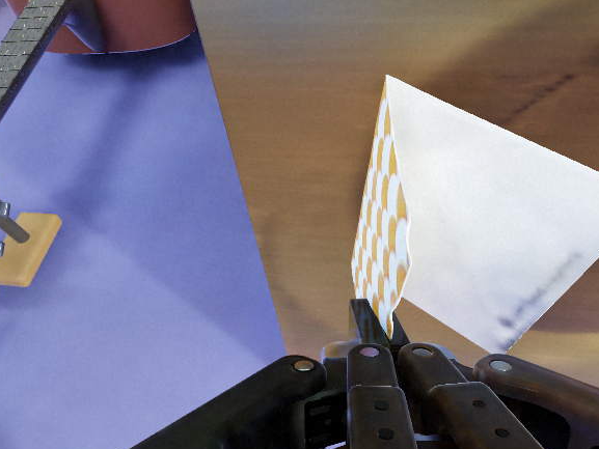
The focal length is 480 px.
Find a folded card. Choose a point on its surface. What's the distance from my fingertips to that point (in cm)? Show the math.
Where the fingertips would meet: pixel (367, 330), depth: about 17.2 cm
Folded card: pixel (484, 196), depth: about 13.2 cm
Forward = object depth - fingertip depth = 13.2 - 17.2 = -4.0 cm
Right of the fingertips: about 2.5 cm
Down from the fingertips: about -4.2 cm
Total distance = sqrt(forward^2 + right^2 + down^2) = sqrt((-4.0)^2 + 2.5^2 + (-4.2)^2) = 6.3 cm
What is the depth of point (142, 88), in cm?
77.2
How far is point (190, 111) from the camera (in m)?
0.728
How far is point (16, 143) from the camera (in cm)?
73.0
